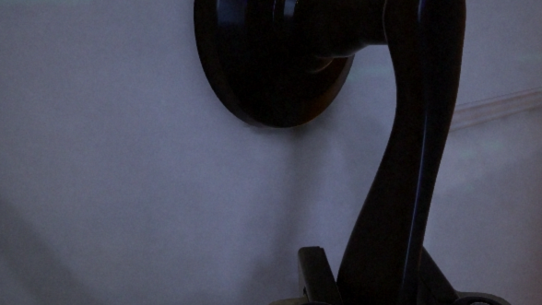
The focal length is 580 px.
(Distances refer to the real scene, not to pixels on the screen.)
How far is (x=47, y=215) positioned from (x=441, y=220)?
200 millimetres

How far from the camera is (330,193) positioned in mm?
206

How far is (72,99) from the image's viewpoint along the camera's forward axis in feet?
0.428

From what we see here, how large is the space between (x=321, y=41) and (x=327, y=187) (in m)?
0.065

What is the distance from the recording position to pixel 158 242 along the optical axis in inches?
6.07

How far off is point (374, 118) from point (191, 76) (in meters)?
0.089

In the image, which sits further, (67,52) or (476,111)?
(476,111)

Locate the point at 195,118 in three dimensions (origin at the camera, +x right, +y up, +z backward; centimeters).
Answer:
(-2.0, 0.9, -15.7)

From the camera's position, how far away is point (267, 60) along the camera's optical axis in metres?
0.158

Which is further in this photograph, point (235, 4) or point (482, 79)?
point (482, 79)

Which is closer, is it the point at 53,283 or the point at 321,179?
the point at 53,283

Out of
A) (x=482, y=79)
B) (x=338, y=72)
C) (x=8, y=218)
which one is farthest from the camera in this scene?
(x=482, y=79)

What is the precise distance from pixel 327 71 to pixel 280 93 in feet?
0.065

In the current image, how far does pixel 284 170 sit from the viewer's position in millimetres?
186

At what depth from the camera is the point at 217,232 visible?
0.556 feet

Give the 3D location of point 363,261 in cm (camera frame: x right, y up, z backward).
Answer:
(2.3, -2.6, -14.2)

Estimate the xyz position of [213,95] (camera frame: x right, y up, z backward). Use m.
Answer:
(-0.016, 0.016, -0.160)

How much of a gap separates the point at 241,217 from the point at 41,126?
0.069 m

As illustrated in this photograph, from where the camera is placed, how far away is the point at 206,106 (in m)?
0.159

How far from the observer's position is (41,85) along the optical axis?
125 mm

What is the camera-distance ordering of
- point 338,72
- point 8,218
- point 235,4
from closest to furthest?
point 8,218 → point 235,4 → point 338,72

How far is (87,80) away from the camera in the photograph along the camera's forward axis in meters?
0.132

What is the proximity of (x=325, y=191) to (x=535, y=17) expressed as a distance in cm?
18.3
